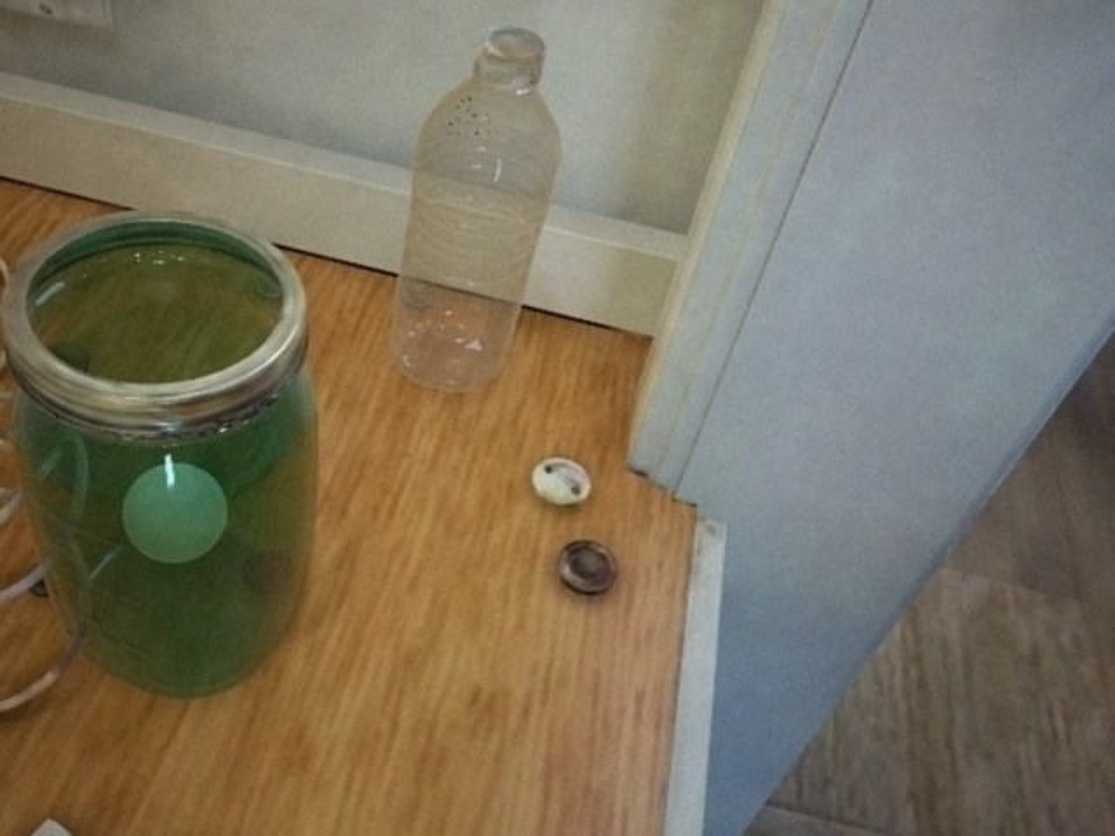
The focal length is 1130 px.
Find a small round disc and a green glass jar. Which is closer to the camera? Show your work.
Small round disc: at (554, 486), depth ≈ 52.9 cm
Green glass jar: at (215, 514), depth ≈ 34.8 cm
Compare the depths: 34.8 < 52.9
Closer to the camera: green glass jar
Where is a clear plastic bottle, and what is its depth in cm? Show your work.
Pixel: (455, 270)
Edge pixels: (408, 219), (536, 245)
Size in pixels = √((536 − 408)² + (245 − 219)²) = 131 px
Physical size ≈ 5.7 cm
Depth = focal length × physical size ÷ size in pixels = 1130 × 5.7 ÷ 131 = 49.2 cm
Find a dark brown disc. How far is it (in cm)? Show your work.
Pixel: (577, 565)
Edge pixels: (566, 547), (609, 590)
Size in pixels = √((609 − 566)² + (590 − 547)²) = 61 px
Physical size ≈ 2.8 cm
Depth = focal length × physical size ÷ size in pixels = 1130 × 2.8 ÷ 61 = 51.9 cm
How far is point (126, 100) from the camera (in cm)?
58.7
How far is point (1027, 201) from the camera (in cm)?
40.1
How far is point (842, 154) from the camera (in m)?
0.401
